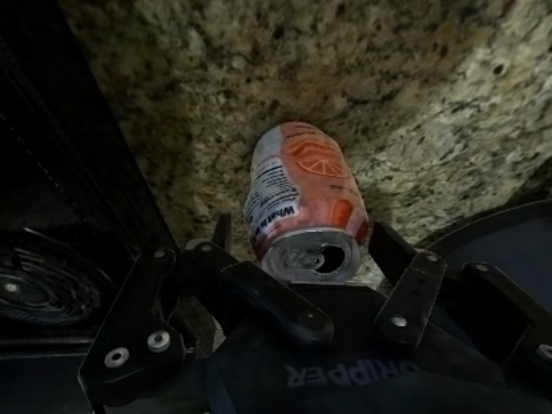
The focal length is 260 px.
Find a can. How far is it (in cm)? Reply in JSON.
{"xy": [281, 212], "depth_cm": 12.9}
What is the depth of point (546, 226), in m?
0.223
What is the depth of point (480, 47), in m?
0.170
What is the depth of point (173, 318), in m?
0.317
